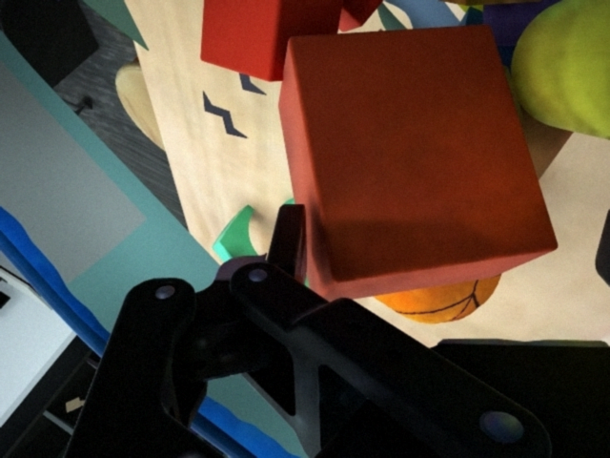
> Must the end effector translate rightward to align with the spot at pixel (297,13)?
no
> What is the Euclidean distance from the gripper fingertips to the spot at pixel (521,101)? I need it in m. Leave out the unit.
0.044
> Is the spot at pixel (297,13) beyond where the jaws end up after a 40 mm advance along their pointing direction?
no
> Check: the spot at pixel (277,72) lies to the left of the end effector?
yes
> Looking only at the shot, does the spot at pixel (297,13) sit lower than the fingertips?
no
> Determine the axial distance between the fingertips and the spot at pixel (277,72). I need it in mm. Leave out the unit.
21
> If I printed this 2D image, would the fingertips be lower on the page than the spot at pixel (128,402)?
no
